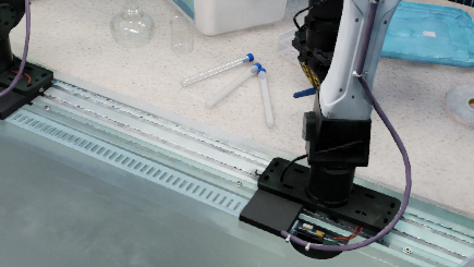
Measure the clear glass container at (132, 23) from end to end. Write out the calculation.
Physical size ~ 7.7 cm
Opposite edges: (113, 38), (145, 13)
Size in the image = sqrt((145 - 113)**2 + (38 - 13)**2) = 41 px
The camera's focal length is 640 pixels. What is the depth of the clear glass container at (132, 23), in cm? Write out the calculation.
Distance from the camera = focal length * physical size / size in the image = 640 * 7.7 / 41 = 120.2 cm
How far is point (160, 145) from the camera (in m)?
1.001
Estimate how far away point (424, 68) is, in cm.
125.9
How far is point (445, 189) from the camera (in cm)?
98.5
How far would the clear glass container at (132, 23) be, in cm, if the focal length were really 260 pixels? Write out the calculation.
Distance from the camera = focal length * physical size / size in the image = 260 * 7.7 / 41 = 48.8 cm
